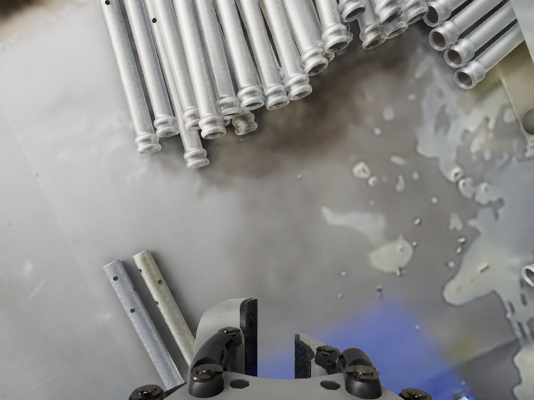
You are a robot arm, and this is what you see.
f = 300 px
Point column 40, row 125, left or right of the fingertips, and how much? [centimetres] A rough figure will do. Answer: 16cm to the left.
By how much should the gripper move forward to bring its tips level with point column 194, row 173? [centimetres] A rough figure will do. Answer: About 3cm.
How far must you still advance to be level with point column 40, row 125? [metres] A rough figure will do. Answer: About 0.02m.
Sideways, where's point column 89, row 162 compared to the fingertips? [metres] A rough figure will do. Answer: 0.13m to the left.
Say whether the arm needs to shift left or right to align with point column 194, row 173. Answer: Left.
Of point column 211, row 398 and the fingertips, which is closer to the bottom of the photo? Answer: Point column 211, row 398.
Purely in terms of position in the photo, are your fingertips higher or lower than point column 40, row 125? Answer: Lower.
